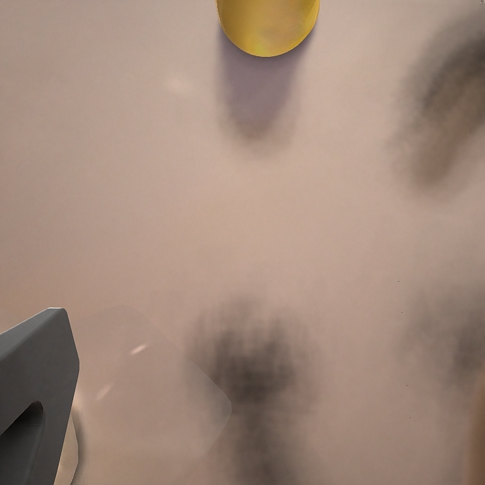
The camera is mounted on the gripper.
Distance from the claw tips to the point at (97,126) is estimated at 25.7 cm.
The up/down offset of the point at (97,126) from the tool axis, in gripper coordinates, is 3.8 cm down.
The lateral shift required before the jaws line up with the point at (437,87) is 12.0 cm to the right.
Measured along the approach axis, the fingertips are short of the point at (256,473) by 9.5 cm.
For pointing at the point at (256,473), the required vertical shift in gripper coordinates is down.
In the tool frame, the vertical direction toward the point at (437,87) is down.
